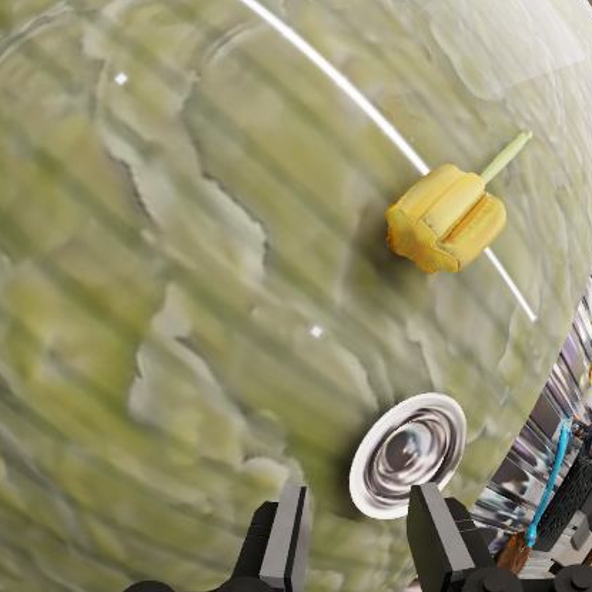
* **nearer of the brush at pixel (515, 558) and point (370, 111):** Point (370, 111)
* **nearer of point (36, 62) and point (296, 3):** Point (36, 62)
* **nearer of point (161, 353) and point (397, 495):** Point (161, 353)
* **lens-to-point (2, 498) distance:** 0.145 meters
